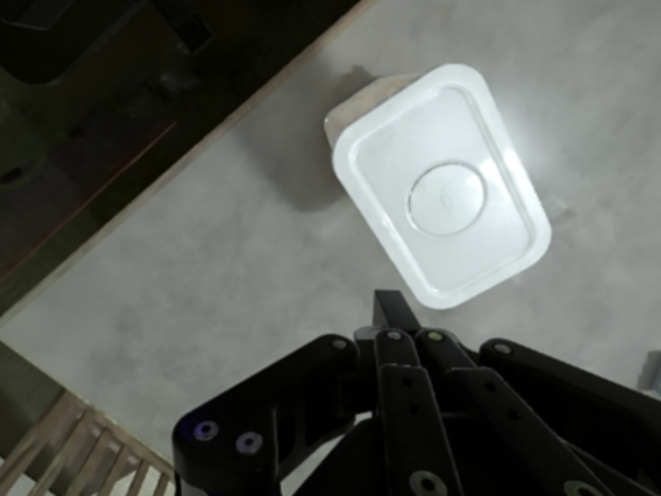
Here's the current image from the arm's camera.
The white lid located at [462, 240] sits 27.6 centimeters from the camera.
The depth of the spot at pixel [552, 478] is 7.2 centimeters.
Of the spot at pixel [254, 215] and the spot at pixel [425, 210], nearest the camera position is the spot at pixel [425, 210].
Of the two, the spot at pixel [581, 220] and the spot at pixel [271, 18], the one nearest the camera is the spot at pixel [581, 220].
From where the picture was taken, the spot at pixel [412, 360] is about 11.1 centimeters away.
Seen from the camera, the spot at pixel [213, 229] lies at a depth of 41.9 centimeters.
